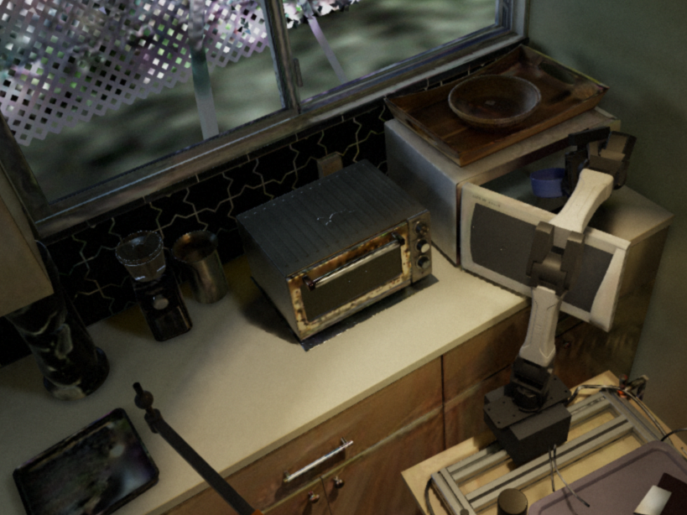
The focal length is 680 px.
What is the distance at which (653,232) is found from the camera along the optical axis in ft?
6.468

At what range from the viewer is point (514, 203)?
5.353 feet

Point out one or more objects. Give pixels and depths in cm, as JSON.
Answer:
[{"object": "coffee grinder", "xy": [146, 250], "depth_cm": 173.2}, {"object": "black baking tray", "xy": [61, 497], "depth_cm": 152.8}, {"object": "grey toaster oven", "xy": [356, 229], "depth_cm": 170.8}, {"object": "counter drawer", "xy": [351, 434], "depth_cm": 173.6}]

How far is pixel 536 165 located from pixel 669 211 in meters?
0.404

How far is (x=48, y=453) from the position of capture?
159.6 centimetres

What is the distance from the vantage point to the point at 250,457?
61.53 inches

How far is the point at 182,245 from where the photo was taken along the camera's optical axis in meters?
1.883

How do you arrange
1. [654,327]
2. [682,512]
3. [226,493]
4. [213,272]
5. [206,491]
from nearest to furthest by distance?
[226,493] < [682,512] < [206,491] < [213,272] < [654,327]

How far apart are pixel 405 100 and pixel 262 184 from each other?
482mm

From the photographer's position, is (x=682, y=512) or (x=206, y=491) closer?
(x=682, y=512)

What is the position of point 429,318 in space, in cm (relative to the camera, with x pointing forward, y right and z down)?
(179.9, 23.0, 16.2)

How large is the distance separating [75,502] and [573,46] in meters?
1.837

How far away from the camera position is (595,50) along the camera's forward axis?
6.487 feet

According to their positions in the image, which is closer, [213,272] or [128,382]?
[128,382]

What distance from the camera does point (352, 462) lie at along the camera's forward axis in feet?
5.958

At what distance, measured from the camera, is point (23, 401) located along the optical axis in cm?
175.2

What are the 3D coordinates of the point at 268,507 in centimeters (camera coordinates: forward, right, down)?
(173.4, -19.2, 64.3)

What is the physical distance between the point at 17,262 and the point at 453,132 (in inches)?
45.45
